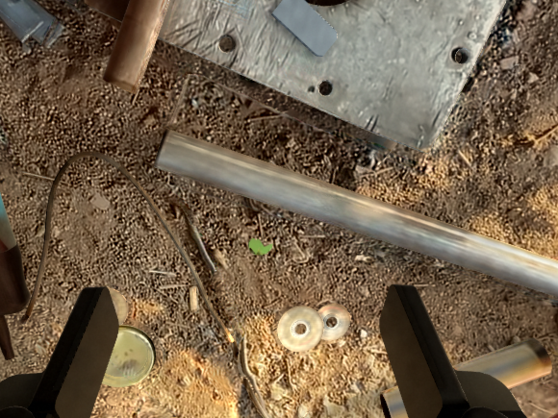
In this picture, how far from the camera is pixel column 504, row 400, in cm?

9.1

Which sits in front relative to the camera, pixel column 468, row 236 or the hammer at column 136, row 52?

hammer at column 136, row 52

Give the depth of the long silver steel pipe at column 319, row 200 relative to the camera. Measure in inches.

16.9

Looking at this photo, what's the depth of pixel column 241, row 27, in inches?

14.2

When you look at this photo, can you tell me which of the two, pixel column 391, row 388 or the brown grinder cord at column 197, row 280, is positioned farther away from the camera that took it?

pixel column 391, row 388

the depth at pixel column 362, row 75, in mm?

386

